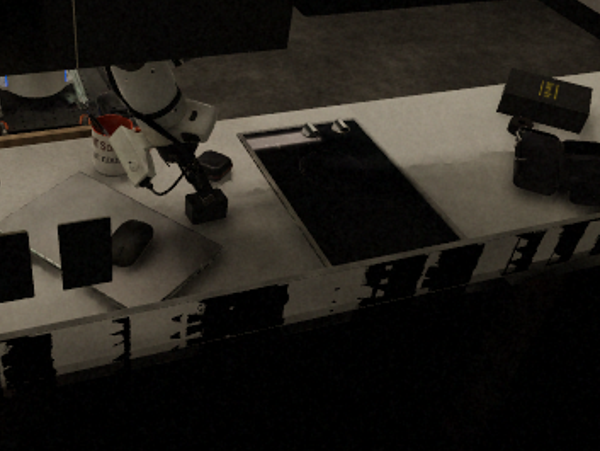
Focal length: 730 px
**What's the distance from my viewpoint to pixel (233, 375)? Use a full sentence.**
Relative to the camera, pixel (233, 375) sits at a depth of 1.48 meters.

**Tell me by how much the open black case at (594, 174) is farther from the camera than pixel (116, 356). Use a full sentence.**
Seen from the camera, the open black case at (594, 174) lies further off than pixel (116, 356) by about 0.61 meters.

**What's the range from the camera to pixel (492, 366)? Tell me briefly.**
The camera sees pixel (492, 366) at a depth of 1.83 meters.

**Which one is closer to the lens, pixel (24, 193) or pixel (577, 405), in this image? Use a full sentence.**
Comparing pixel (24, 193) and pixel (577, 405), the smaller distance from the camera belongs to pixel (24, 193).

